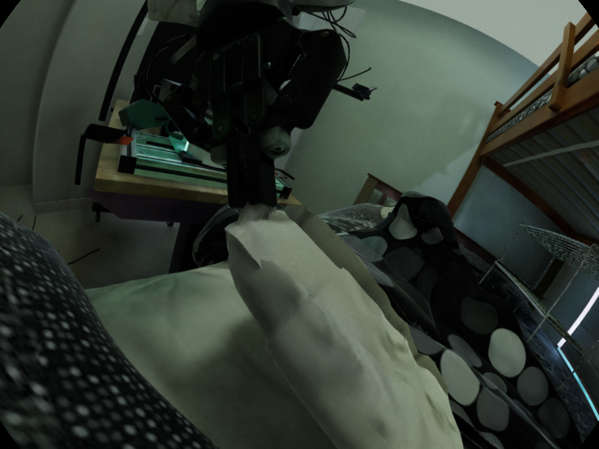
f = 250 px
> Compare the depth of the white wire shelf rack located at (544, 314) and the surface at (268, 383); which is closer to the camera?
surface at (268, 383)
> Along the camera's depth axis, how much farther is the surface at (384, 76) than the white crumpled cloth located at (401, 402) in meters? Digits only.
1.481
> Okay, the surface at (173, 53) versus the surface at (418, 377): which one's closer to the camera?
surface at (418, 377)
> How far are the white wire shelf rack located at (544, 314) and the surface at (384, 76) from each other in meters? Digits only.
1.812
